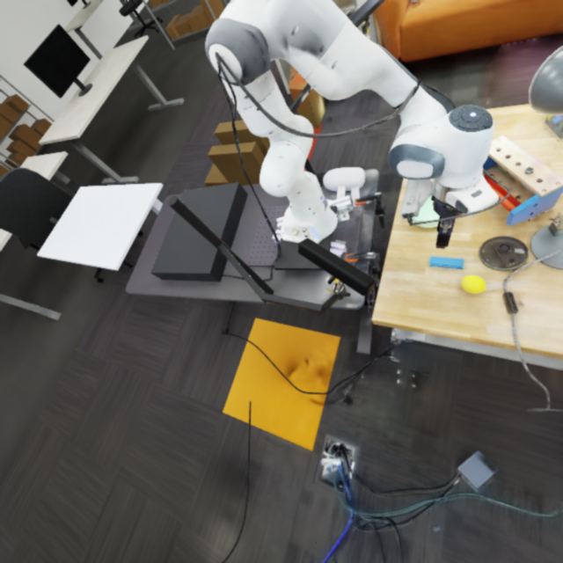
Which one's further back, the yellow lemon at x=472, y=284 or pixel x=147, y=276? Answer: pixel x=147, y=276
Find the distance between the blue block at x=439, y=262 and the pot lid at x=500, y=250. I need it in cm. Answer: 16.2
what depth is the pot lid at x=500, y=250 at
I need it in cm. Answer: 86.8
